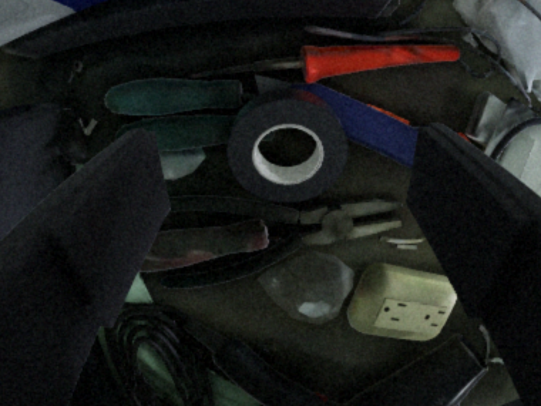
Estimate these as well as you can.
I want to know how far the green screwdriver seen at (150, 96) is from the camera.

It's about 20.5 cm away.

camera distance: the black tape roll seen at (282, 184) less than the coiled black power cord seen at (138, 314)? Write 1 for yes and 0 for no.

1

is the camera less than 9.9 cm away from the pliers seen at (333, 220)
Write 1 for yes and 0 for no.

0

